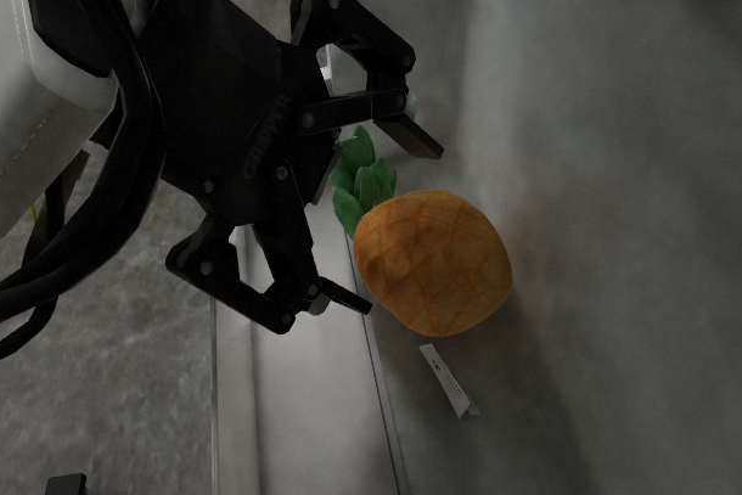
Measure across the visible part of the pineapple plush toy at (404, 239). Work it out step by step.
Actual size: about 7.4 cm
Edge pixels: (368, 288), (442, 189)
Size in the image = sqrt((442 - 368)^2 + (288 - 189)^2) = 124 px
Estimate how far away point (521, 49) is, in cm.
28.7
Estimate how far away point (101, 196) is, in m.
0.104
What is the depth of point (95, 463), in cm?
124.9
